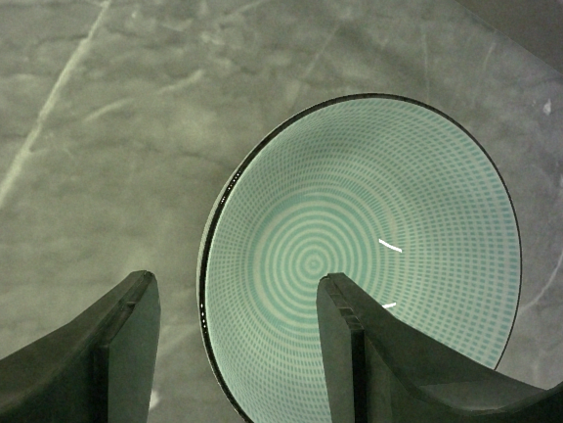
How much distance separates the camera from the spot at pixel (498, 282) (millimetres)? About 219 mm.
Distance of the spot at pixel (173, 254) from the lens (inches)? About 8.8 in.
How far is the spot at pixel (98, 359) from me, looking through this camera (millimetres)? About 100 mm.
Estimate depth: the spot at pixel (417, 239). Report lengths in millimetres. About 236 mm.
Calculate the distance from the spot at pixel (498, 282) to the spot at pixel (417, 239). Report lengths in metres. About 0.033 m.
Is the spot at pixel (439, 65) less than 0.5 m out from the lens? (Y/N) Y.
